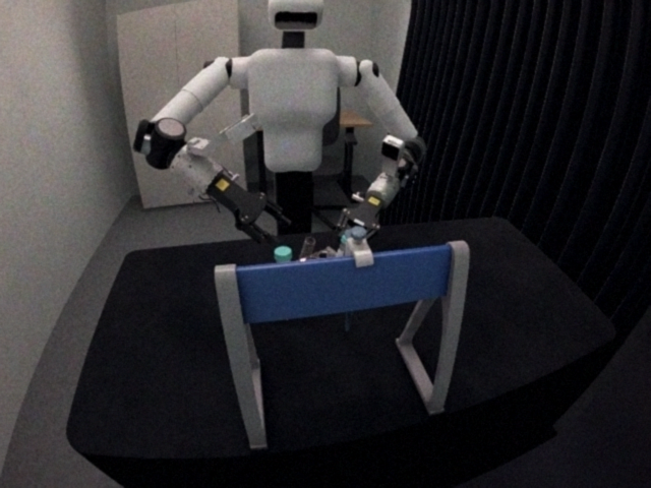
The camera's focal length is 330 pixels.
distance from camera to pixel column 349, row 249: 37.8 cm
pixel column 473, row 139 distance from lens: 133.3 cm
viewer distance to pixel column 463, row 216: 142.4 cm
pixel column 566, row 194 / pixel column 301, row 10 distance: 93.8 cm
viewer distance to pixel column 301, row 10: 70.9 cm
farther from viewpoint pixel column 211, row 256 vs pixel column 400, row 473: pixel column 211, row 256
